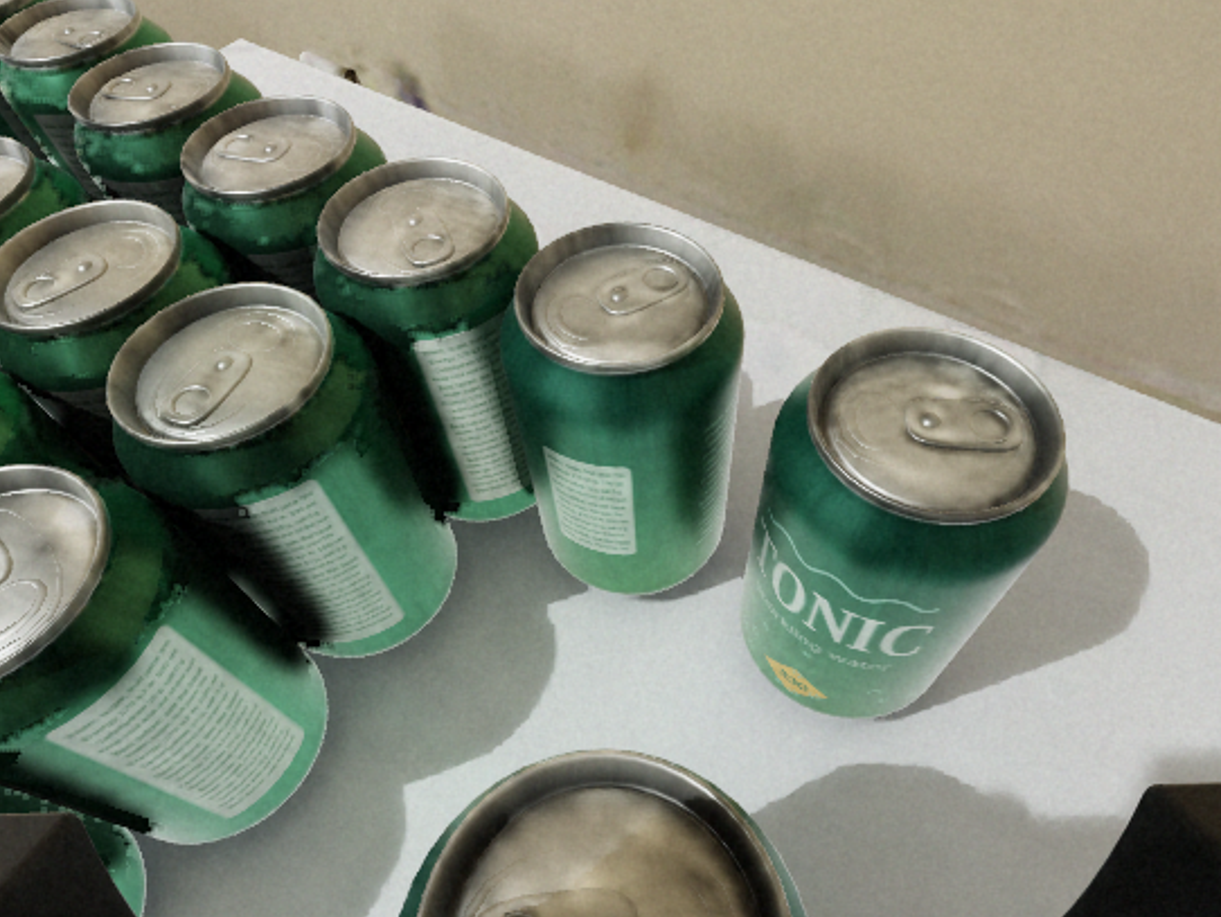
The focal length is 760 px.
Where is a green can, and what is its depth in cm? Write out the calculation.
Pixel: (12, 618)
Opposite edges: (33, 794), (136, 491)
Apparent size = √((136 − 33)² + (794 − 491)²) = 320 px
Actual size ≈ 6.9 cm
Distance from the camera = focal length × actual size / apparent size = 760 × 6.9 / 320 = 16.4 cm
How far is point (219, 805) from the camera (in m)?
0.210
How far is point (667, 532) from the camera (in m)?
0.235
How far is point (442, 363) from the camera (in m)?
0.218
